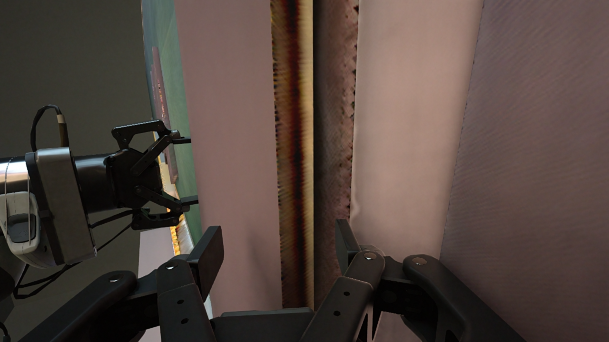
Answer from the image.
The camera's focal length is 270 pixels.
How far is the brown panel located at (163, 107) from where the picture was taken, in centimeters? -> Somewhere near 108.0 cm.
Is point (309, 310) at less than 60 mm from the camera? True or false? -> False
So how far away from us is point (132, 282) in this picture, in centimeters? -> Estimated at 10.2 cm.
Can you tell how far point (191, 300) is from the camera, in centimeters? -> Point (191, 300) sits about 8.4 cm away.
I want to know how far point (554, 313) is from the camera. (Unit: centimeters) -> Close to 7.9 cm.
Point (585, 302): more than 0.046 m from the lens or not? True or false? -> True
